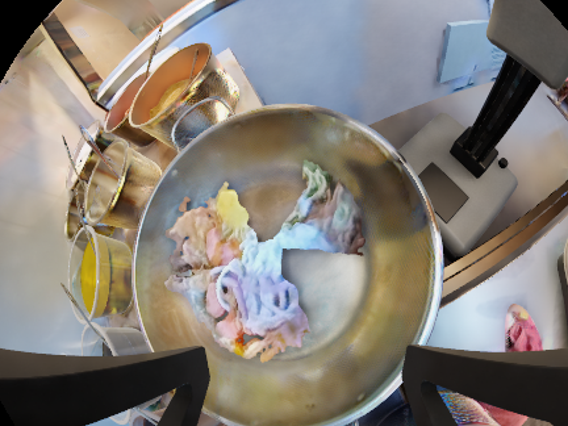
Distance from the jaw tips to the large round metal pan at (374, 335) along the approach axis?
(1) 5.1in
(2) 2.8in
1
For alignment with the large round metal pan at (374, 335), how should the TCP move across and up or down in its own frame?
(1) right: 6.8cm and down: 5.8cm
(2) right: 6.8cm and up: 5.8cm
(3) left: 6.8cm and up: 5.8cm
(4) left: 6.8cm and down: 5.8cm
1
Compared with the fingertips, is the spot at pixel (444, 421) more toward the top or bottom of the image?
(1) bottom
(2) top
1
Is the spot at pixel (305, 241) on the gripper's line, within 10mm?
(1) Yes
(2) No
2
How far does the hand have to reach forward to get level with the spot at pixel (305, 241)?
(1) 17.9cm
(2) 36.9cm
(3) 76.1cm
1
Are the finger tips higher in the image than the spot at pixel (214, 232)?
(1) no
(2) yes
1
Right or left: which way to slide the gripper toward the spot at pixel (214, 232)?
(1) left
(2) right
1
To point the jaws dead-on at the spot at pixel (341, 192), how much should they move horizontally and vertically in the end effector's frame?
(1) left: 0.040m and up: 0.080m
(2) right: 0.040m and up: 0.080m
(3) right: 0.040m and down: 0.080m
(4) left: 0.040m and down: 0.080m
2
